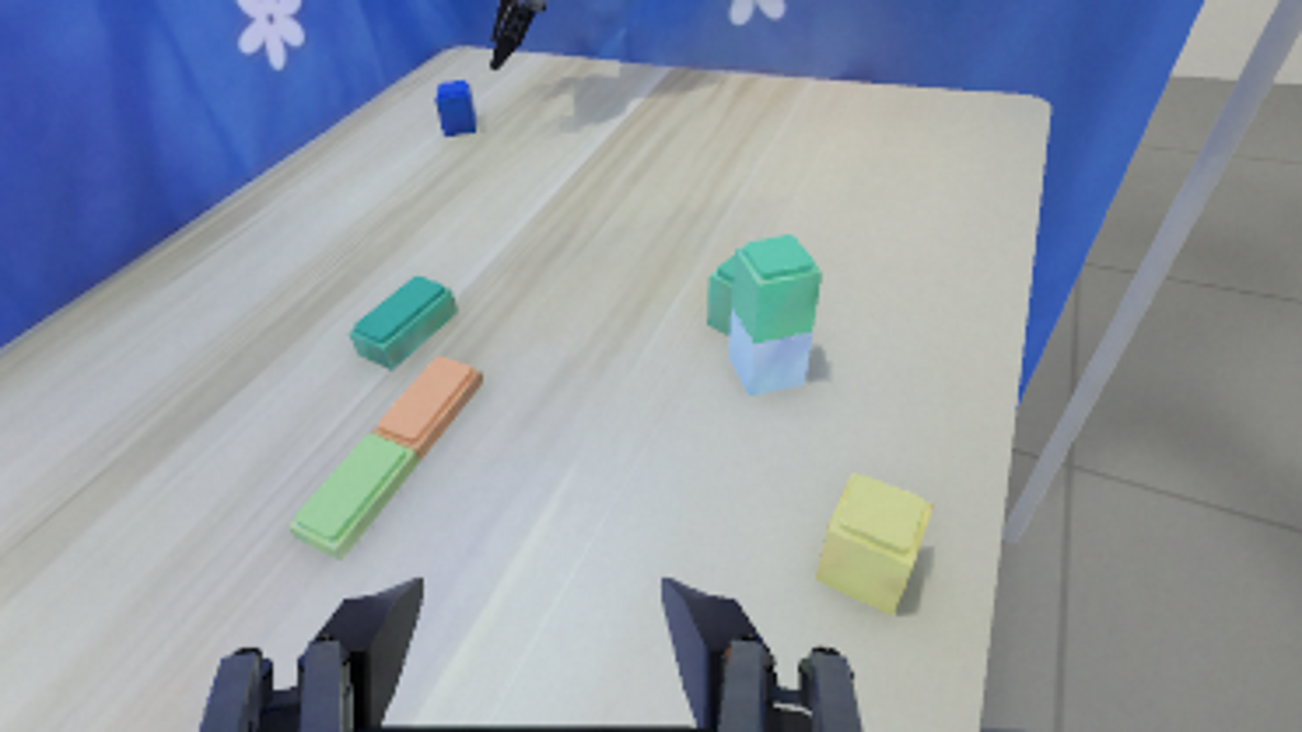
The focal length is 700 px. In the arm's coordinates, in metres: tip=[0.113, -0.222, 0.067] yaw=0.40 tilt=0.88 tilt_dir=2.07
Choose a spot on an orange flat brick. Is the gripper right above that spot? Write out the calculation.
Orange flat brick: pixel (442, 394)
Going straight down, the gripper lands at: (578, 724)
Offset right in the image ~ -0.070 m
Offset up in the image ~ 0.168 m
Image right, in the arm's axes = (cos(yaw), sin(yaw)) = (cos(0.40), sin(0.40)) = (0.921, 0.389)
Image up, in the arm's axes = (-sin(yaw), cos(yaw)) = (-0.389, 0.921)
Move = offset right * image right + offset up * image up = -0.070 * (0.921, 0.389) + 0.168 * (-0.389, 0.921) = (-0.130, 0.127) m
Target = tip + move = (0.113, -0.222) + (-0.130, 0.127) = (-0.017, -0.095) m
Length of the move = sqrt((-0.130)**2 + 0.127**2) = 0.182 m
Lined up (within 0.02 m)? 0.182 >= 0.02, so no
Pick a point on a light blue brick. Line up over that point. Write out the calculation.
Light blue brick: pixel (761, 362)
Going straight down, the gripper lands at: (578, 724)
Offset right in the image ~ 0.103 m
Offset up in the image ~ 0.161 m
Image right, in the arm's axes = (cos(yaw), sin(yaw)) = (cos(0.40), sin(0.40)) = (0.921, 0.389)
Image up, in the arm's axes = (-sin(yaw), cos(yaw)) = (-0.389, 0.921)
Move = offset right * image right + offset up * image up = 0.103 * (0.921, 0.389) + 0.161 * (-0.389, 0.921) = (0.032, 0.188) m
Target = tip + move = (0.113, -0.222) + (0.032, 0.188) = (0.145, -0.034) m
Length of the move = sqrt(0.032**2 + 0.188**2) = 0.191 m
Lined up already (within 0.02 m)? 0.191 >= 0.02, so no
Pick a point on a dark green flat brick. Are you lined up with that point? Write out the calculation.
Dark green flat brick: pixel (428, 299)
Going straight down, the gripper lands at: (578, 724)
Offset right in the image ~ -0.086 m
Offset up in the image ~ 0.243 m
Image right, in the arm's axes = (cos(yaw), sin(yaw)) = (cos(0.40), sin(0.40)) = (0.921, 0.389)
Image up, in the arm's axes = (-sin(yaw), cos(yaw)) = (-0.389, 0.921)
Move = offset right * image right + offset up * image up = -0.086 * (0.921, 0.389) + 0.243 * (-0.389, 0.921) = (-0.174, 0.190) m
Target = tip + move = (0.113, -0.222) + (-0.174, 0.190) = (-0.061, -0.032) m
Length of the move = sqrt((-0.174)**2 + 0.190**2) = 0.258 m
Lined up (within 0.02 m)? 0.258 >= 0.02, so no
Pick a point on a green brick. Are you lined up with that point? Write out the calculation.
Green brick: pixel (764, 281)
Going straight down, the gripper lands at: (578, 724)
Offset right in the image ~ 0.100 m
Offset up in the image ~ 0.163 m
Image right, in the arm's axes = (cos(yaw), sin(yaw)) = (cos(0.40), sin(0.40)) = (0.921, 0.389)
Image up, in the arm's axes = (-sin(yaw), cos(yaw)) = (-0.389, 0.921)
Move = offset right * image right + offset up * image up = 0.100 * (0.921, 0.389) + 0.163 * (-0.389, 0.921) = (0.029, 0.189) m
Target = tip + move = (0.113, -0.222) + (0.029, 0.189) = (0.142, -0.033) m
Length of the move = sqrt(0.029**2 + 0.189**2) = 0.191 m
Lined up (within 0.02 m)? 0.191 >= 0.02, so no
